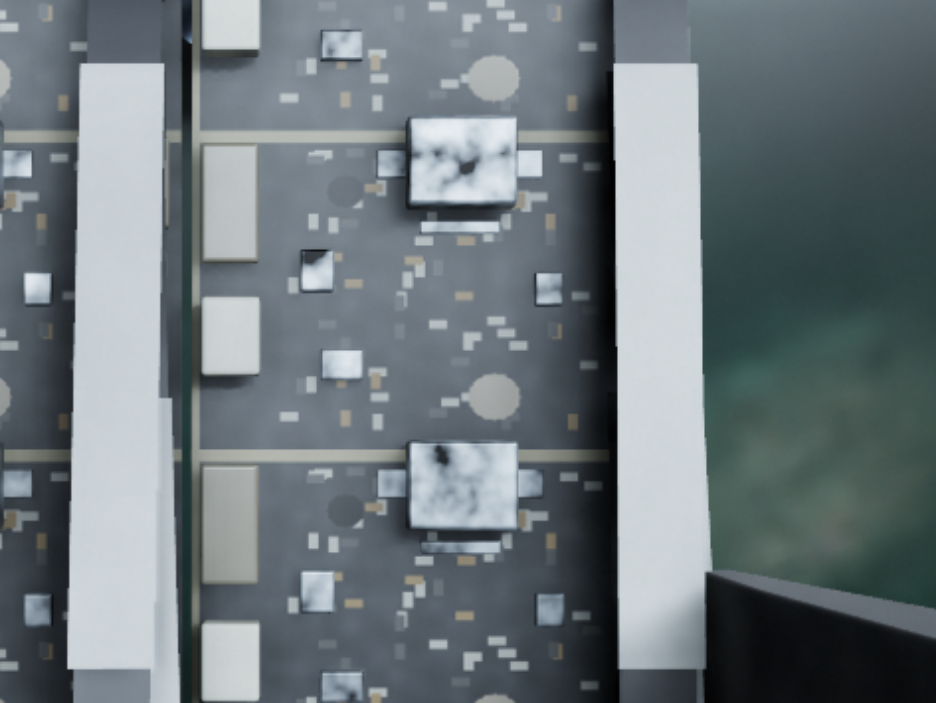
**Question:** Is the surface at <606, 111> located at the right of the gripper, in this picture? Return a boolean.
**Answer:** true

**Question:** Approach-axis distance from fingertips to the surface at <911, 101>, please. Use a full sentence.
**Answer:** The surface at <911, 101> lies ahead of the gripper tips, along the gripper axis, by 10.7 cm.

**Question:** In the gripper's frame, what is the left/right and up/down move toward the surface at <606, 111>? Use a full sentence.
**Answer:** It's 3.2 cm right and 3.7 cm up in the gripper's frame.

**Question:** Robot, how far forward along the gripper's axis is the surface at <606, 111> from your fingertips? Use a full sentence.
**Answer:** The remaining forward travel before the fingers are even with the surface at <606, 111> is 1.5 cm.

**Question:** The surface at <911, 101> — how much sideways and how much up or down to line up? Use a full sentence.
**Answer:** The planar move that aligns the end effector with the surface at <911, 101> is 8.5 cm right and 2.0 cm up.

